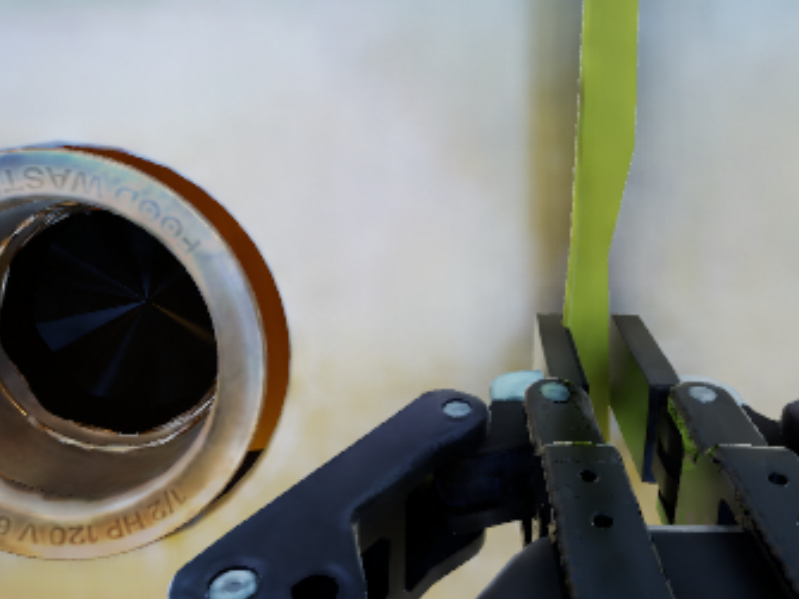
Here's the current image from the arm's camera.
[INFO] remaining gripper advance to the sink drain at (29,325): 2.2 inches
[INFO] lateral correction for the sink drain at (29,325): Left
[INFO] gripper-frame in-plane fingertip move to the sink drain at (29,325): 6.9 inches left, then 0.7 inches down
